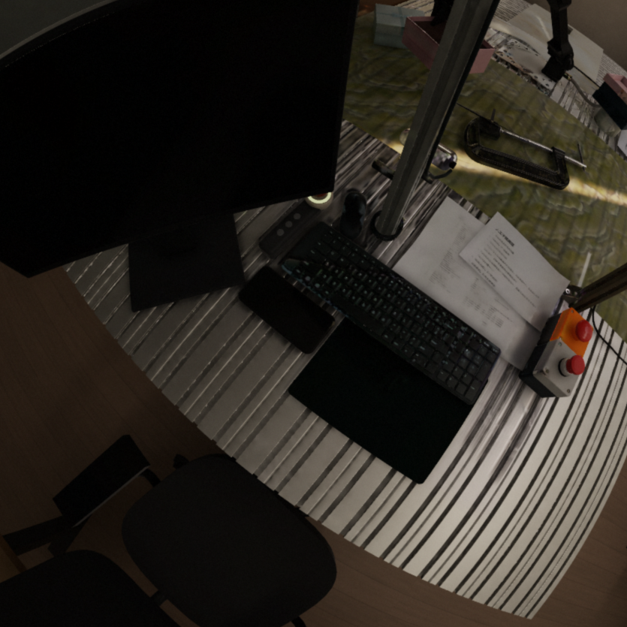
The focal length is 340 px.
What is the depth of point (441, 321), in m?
0.539
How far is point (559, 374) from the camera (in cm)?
46.7
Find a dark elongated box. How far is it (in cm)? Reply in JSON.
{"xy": [288, 230], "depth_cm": 54.8}
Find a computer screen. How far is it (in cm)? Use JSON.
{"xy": [222, 124], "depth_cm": 29.9}
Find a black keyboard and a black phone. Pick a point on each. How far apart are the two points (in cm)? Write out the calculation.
Black keyboard: at (443, 351), depth ≈ 52.2 cm
Black phone: at (278, 301), depth ≈ 52.6 cm
Gap in the image plane ≈ 27.3 cm
Depth gap = 52.6 - 52.2 = 0.4 cm
Total distance = √(gap in the image plane² + depth gap²) = √(27.3² + 0.4²) = 27.3 cm
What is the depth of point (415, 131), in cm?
35.3
